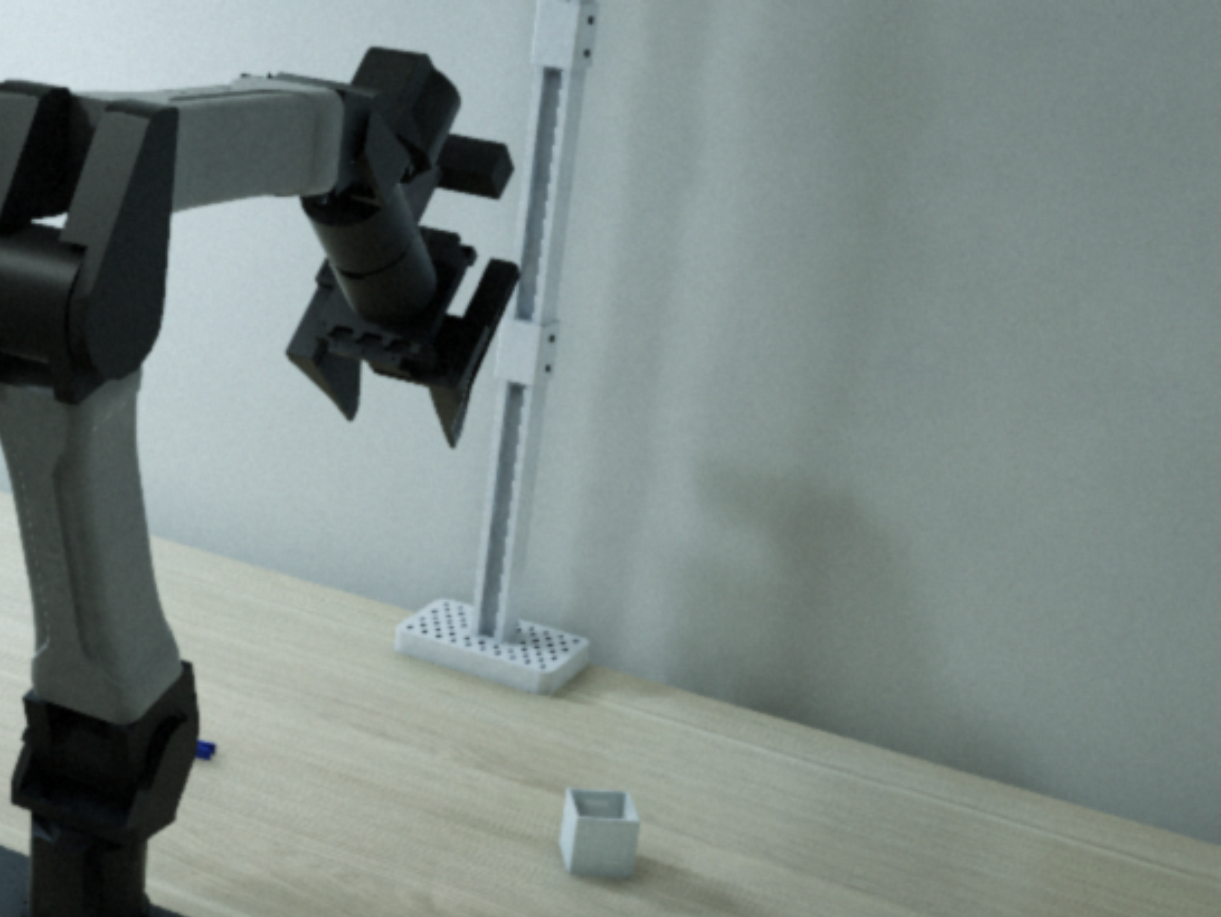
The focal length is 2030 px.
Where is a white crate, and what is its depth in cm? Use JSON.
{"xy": [604, 835], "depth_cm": 121.3}
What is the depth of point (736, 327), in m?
1.444
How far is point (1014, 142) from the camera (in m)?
1.322
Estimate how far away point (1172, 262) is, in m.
1.292
